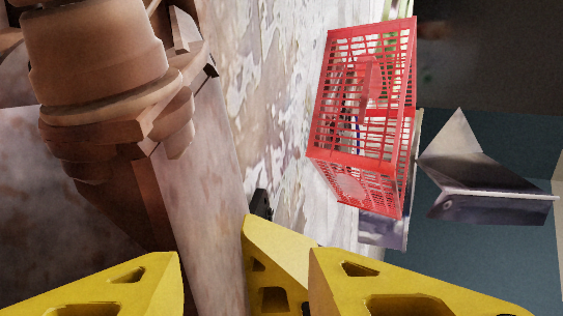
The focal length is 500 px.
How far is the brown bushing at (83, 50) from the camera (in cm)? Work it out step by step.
Real span ~ 3.0 cm
Opposite edges: (30, 63), (154, 35)
Apparent span = sqrt((154 - 30)**2 + (63 - 35)**2) = 127 px
Depth = focal length * real span / apparent span = 500 * 3.0 / 127 = 11.8 cm
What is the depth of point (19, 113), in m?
0.18
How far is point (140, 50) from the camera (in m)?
0.12
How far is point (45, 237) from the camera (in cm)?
18.4
